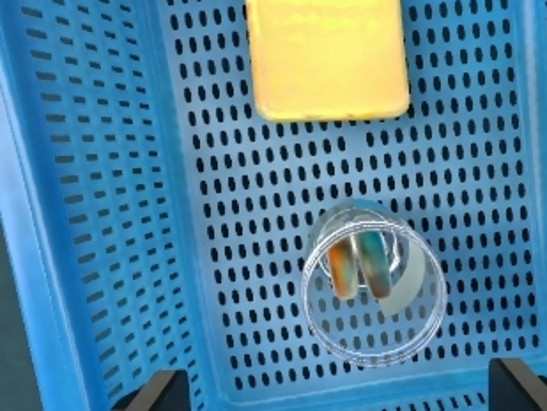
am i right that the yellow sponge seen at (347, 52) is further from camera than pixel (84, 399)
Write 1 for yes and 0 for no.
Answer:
1
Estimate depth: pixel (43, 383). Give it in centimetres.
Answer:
21.8 centimetres
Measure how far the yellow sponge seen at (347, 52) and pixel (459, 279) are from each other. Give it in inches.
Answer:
5.1 inches
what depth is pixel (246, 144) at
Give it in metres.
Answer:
0.303 metres
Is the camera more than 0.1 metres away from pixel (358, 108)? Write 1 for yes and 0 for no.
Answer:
1
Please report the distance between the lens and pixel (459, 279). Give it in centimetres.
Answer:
30.0 centimetres
